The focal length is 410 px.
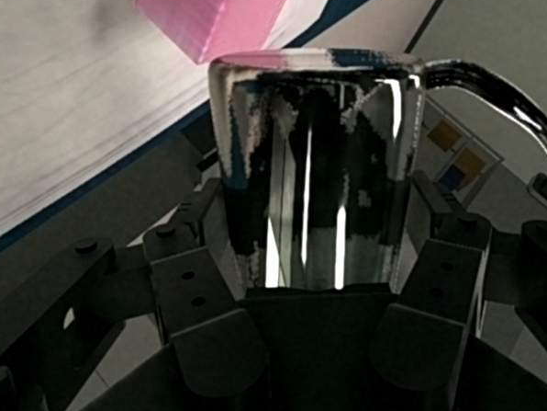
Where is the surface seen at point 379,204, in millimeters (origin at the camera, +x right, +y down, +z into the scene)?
(31, -1, 115)

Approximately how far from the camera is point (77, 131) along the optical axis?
34.4 centimetres

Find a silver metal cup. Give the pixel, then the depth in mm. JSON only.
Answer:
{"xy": [324, 184], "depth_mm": 107}

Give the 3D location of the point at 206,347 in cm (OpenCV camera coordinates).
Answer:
(-0.9, 2.0, 6.8)

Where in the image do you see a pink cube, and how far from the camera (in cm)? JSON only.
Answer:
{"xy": [230, 7], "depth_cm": 23.2}

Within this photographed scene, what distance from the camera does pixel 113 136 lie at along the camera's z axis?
15.12 inches

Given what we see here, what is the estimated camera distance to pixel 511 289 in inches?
4.11

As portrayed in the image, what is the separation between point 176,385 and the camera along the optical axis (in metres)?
0.074

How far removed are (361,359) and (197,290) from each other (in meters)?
0.032

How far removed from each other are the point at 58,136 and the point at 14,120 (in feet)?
0.149

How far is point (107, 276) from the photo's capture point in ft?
0.367

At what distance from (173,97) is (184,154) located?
0.886 ft

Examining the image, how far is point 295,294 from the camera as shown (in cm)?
9.2

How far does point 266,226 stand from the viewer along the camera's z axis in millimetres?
120

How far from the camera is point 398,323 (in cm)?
6.8
